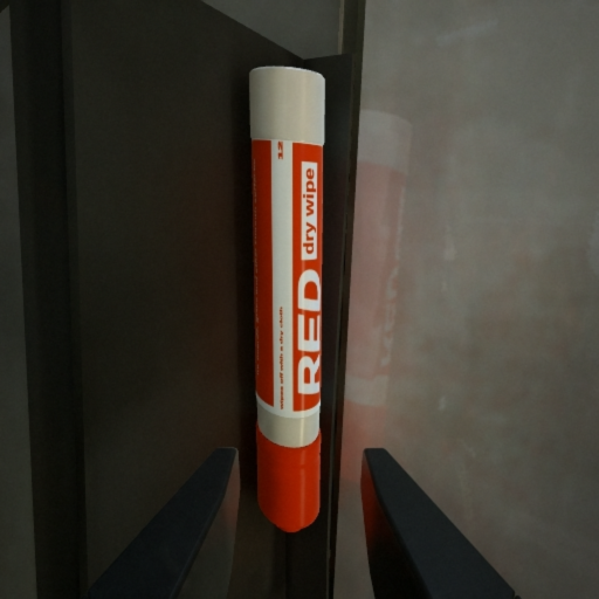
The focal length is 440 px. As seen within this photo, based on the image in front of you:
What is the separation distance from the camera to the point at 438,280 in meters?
0.11

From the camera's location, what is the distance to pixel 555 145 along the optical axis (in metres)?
0.09

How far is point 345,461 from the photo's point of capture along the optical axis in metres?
0.14

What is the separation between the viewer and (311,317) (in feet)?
0.36

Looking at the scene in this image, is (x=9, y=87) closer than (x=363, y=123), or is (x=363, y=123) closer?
(x=363, y=123)

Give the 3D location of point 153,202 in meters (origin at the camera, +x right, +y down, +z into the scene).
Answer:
(-0.032, -0.021, 0.095)

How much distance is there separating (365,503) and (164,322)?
58mm

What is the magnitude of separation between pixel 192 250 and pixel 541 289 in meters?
0.08

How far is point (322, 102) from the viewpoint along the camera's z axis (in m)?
0.10

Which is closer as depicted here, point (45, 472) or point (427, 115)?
point (45, 472)

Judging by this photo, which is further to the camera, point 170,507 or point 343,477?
point 343,477

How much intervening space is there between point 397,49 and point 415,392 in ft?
0.30

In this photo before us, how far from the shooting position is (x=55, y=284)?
0.07 meters

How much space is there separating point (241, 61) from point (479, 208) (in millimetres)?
69

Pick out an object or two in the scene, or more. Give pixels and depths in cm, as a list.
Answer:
- red marker (279, 242): 10.5 cm

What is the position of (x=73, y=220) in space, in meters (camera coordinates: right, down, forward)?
(-0.035, -0.012, 0.068)

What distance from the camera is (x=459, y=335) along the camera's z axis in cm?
10.9

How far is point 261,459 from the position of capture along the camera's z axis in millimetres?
120
